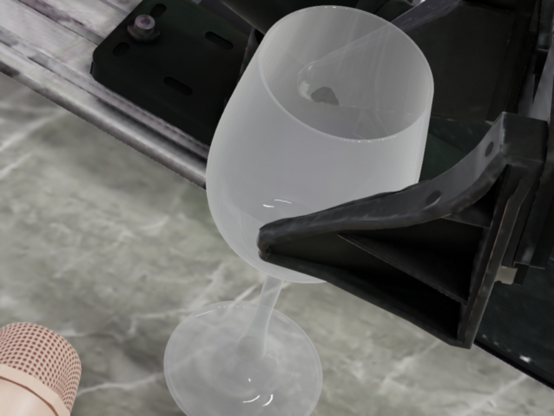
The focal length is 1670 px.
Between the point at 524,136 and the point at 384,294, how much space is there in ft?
0.331

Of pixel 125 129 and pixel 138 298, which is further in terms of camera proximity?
pixel 125 129

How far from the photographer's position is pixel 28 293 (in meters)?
0.754

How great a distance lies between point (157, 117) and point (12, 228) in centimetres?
10.2

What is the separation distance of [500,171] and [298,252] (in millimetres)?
104

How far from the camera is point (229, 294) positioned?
77.6cm

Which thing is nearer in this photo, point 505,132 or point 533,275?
point 505,132

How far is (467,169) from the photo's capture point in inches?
20.46

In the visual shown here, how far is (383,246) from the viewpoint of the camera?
56.6 cm

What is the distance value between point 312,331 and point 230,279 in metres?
0.046

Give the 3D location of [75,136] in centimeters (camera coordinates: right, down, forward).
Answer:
(-9.8, -3.5, 81.6)

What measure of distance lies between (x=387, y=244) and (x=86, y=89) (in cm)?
31.9

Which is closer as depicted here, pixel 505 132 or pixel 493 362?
pixel 505 132

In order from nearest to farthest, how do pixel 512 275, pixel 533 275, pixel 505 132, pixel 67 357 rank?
pixel 505 132
pixel 512 275
pixel 67 357
pixel 533 275

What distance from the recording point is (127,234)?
0.786m

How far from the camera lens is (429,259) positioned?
56.4 cm

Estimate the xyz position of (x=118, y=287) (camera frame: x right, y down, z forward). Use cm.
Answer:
(-7.3, 3.6, 76.6)

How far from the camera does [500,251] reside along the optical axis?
1.723ft

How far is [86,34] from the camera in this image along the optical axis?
34.18 inches

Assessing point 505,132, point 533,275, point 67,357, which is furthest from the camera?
point 533,275

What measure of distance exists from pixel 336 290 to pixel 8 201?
6.27 inches

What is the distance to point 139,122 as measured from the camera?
0.840m

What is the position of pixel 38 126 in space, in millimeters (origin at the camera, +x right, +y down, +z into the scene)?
(-116, -40, 815)
